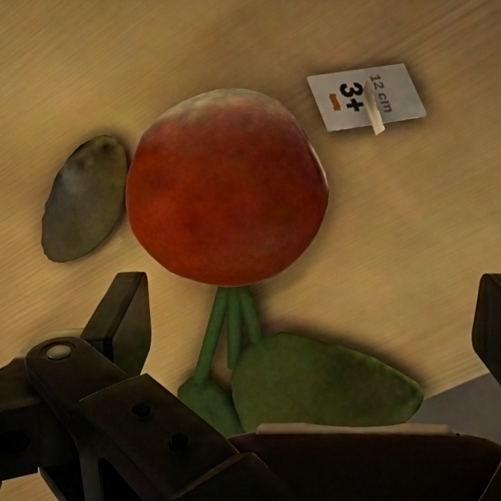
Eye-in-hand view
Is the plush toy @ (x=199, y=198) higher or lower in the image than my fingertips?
Higher
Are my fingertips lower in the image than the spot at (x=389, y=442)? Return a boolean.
False
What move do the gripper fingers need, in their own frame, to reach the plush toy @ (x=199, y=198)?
34 mm left, 13 mm up, 45 mm forward
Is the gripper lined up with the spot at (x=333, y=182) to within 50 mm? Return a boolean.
True
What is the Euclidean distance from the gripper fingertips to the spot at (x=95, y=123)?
Approximately 174 mm
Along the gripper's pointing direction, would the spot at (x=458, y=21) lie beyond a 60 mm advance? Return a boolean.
True
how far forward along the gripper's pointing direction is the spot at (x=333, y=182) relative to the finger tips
Approximately 108 mm
